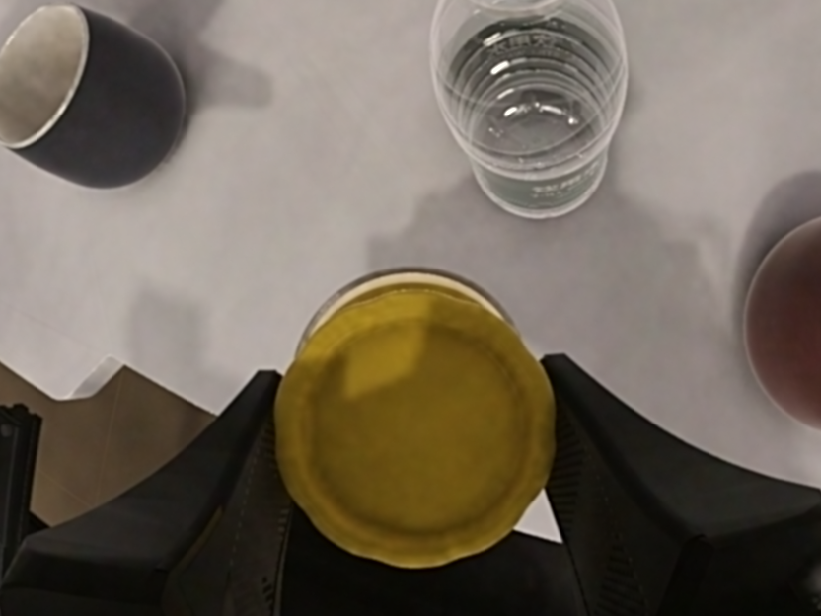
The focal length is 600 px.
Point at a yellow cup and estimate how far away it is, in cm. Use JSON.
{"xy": [407, 413], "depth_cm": 10.2}
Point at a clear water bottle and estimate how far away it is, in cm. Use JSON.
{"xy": [502, 82], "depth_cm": 13.7}
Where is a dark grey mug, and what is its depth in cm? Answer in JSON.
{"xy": [70, 114], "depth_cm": 23.5}
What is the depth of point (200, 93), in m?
0.317
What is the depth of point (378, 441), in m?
0.101
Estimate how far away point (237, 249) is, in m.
0.301
